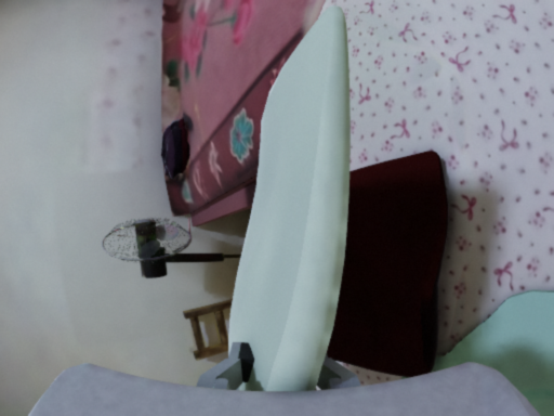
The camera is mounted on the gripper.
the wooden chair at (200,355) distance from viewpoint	134.1 cm.
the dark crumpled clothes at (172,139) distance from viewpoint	129.4 cm.
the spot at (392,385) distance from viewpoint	8.6 cm.
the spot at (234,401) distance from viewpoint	8.2 cm.
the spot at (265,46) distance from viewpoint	64.2 cm.
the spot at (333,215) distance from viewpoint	9.2 cm.
